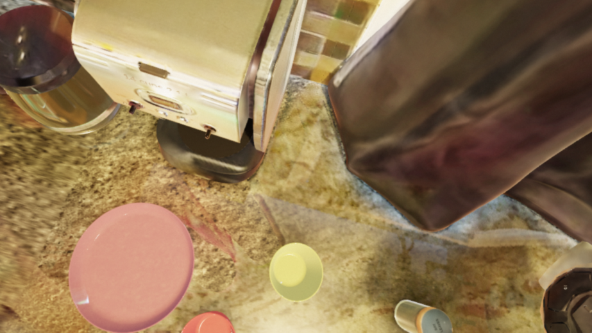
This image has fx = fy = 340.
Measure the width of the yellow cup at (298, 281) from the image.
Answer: 7.6 centimetres
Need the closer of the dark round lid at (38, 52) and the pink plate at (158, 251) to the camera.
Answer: The dark round lid
